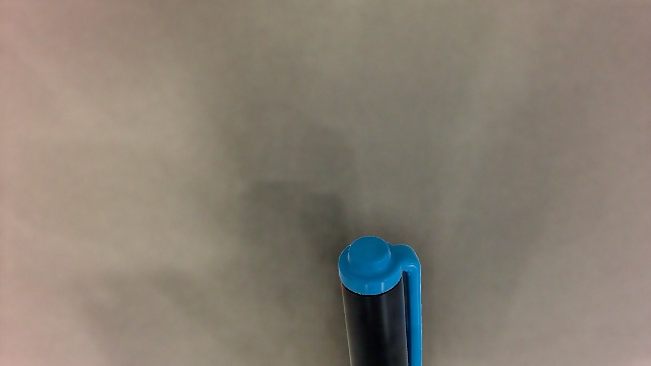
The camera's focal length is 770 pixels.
(1) What's the range from the camera to point (550, 321)? Use meters. A rough figure will do.
Solution: 0.15 m.
(2) Estimate how far from the lens point (168, 123) is. Use meters. A rough figure will do.
Solution: 0.12 m.
(3) Determine the distance from point (151, 185) to point (614, 81). Use meters. A rough figure will do.
Solution: 0.08 m.
(4) Give the 3D distance separating point (550, 321) and point (220, 109). Use meters. A rough figure will do.
Solution: 0.08 m.
(5) How far back from the lens is point (151, 185)? Use meters. A rough figure will do.
Solution: 0.13 m.
